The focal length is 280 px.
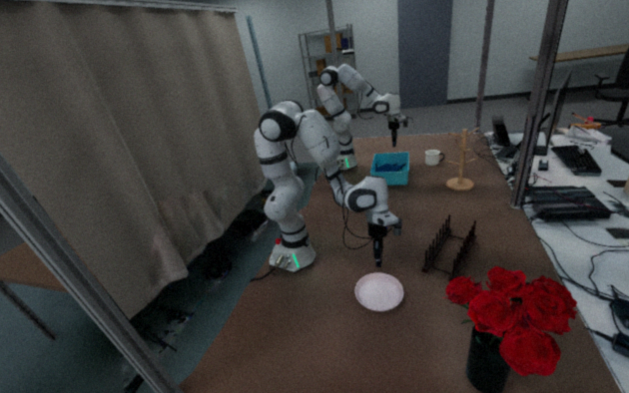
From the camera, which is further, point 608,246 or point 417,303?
point 608,246

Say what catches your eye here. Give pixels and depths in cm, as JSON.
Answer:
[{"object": "black electronic box", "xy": [534, 191], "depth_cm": 142.2}, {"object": "white sheet", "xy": [574, 134], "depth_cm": 193.2}, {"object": "pale pink plate", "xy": [375, 290], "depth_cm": 109.2}]

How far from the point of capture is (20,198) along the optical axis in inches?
20.24

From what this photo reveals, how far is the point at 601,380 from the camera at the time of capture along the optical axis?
0.72 meters

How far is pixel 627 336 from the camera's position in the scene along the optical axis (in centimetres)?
77.7

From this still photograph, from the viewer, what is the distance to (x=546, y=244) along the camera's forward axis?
3.782 ft

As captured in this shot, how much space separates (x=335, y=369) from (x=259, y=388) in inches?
9.58

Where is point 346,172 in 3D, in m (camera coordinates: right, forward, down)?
(0.246, 2.091, -0.185)

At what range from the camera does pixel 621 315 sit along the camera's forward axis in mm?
837

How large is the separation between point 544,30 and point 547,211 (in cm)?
76.1

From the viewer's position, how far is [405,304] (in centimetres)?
101.9

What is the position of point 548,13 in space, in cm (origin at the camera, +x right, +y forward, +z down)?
(85.9, 101.2, -67.1)

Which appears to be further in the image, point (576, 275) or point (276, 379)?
point (576, 275)

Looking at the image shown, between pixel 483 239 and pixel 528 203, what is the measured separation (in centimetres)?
37.4

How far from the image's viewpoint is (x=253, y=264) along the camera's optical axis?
2.47 meters

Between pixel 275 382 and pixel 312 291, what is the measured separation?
35.9 cm

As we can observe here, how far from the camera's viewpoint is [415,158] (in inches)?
82.62

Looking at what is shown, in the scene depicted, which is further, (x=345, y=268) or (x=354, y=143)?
(x=354, y=143)
